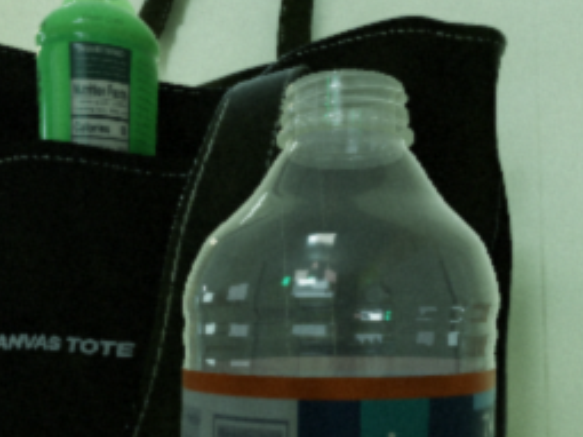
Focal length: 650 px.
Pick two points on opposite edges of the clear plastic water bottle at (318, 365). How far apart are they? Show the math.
Actual size ~ 5.8 cm
Edges: (185, 364), (495, 368)
Apparent size = sqrt((495 - 185)**2 + (368 - 364)**2) = 310 px
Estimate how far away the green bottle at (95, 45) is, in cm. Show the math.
Actual size ~ 6.1 cm
Edges: (37, 45), (157, 45)
Apparent size = 157 - 37 = 120 px
Distance from the camera = focal length * actual size / apparent size = 650 * 6.1 / 120 = 33.0 cm
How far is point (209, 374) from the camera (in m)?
0.12
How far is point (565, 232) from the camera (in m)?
0.49
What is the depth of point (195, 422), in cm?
12.1
